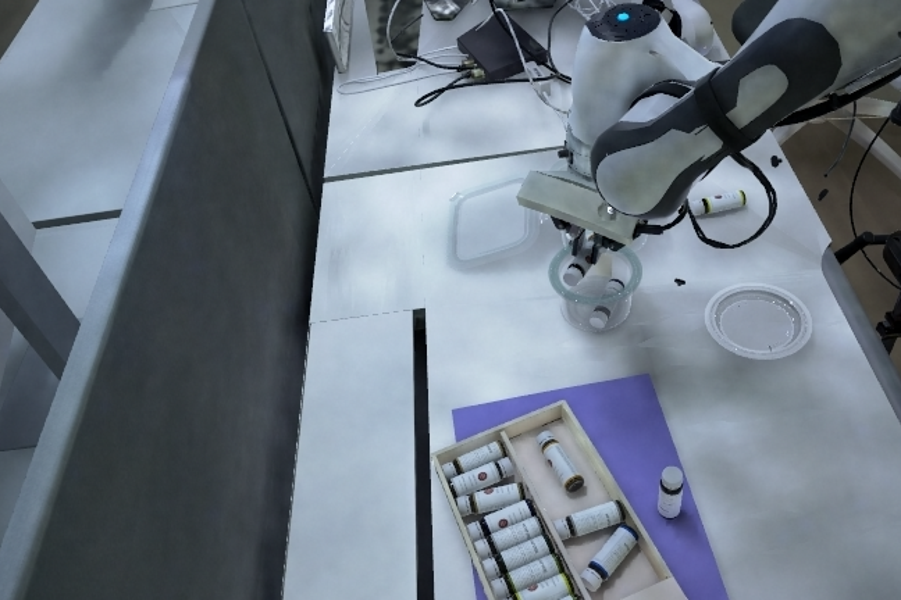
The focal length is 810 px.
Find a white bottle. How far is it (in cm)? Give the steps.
Position in the image: (713, 202)
Edge pixels: (703, 206), (745, 197)
Size in the image = sqrt((745 - 703)^2 + (206 - 197)^2) = 43 px
True size ≈ 6.4 cm
Distance from the camera = focal length * true size / size in the image = 810 * 6.4 / 43 = 120.6 cm
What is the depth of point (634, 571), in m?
0.86
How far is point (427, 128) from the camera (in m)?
1.49
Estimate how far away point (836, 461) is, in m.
0.92
